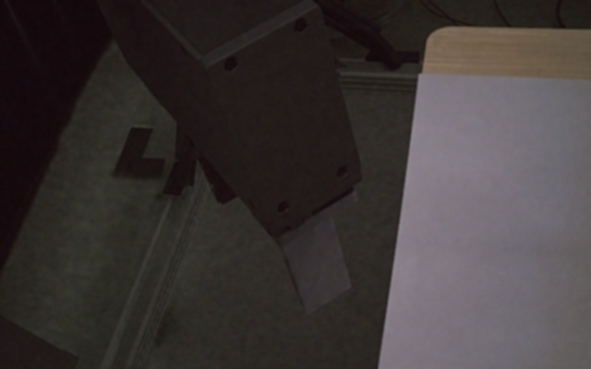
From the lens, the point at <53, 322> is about 1.52 m away.
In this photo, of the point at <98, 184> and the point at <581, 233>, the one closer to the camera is the point at <581, 233>.
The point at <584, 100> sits 0.81 m from the camera.
